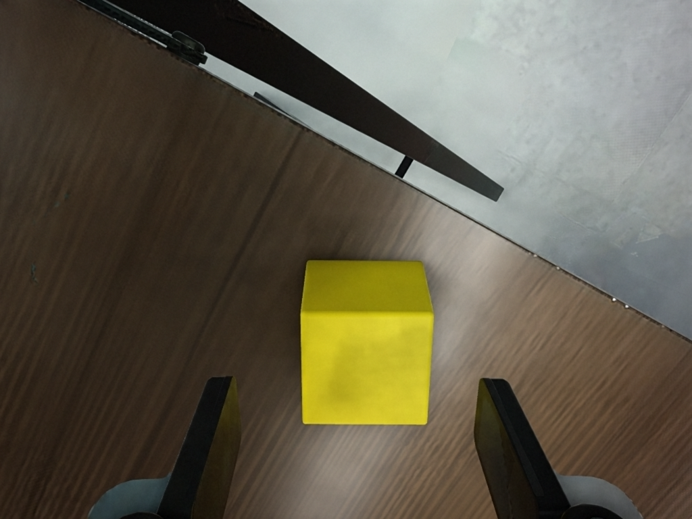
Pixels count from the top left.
Operator: What distance is pixel (57, 51) from the camera at (cm)?
Robot: approximately 14.9 centimetres
Operator: Estimate depth: pixel (618, 5). In cm, please.
Robot: approximately 78.2 centimetres
Operator: In this picture, how far from the camera is pixel (378, 382) (cm)?
Robot: approximately 15.0 centimetres
Operator: Distance of pixel (392, 134) from the lens (cm)?
Robot: approximately 41.6 centimetres
Operator: If I'm looking through this camera, how far away is pixel (226, 457) (cm)?
Robot: approximately 10.7 centimetres
Operator: Find the distance between pixel (601, 224) and the camera. In cm, please.
Robot: approximately 88.2 centimetres
Operator: What's the camera's distance to pixel (640, 455) (cm)?
Robot: approximately 19.0 centimetres
